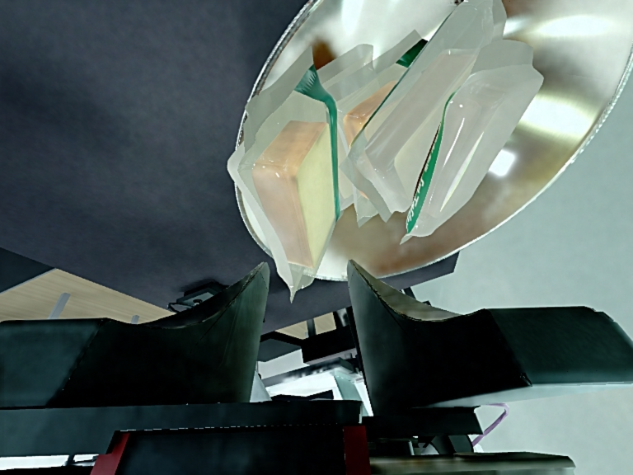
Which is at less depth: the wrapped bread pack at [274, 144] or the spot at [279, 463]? the spot at [279, 463]
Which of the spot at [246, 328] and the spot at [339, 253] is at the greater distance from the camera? the spot at [339, 253]
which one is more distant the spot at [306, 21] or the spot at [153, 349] the spot at [306, 21]
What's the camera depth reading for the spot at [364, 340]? approx. 114 mm
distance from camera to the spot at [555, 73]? approx. 178 mm
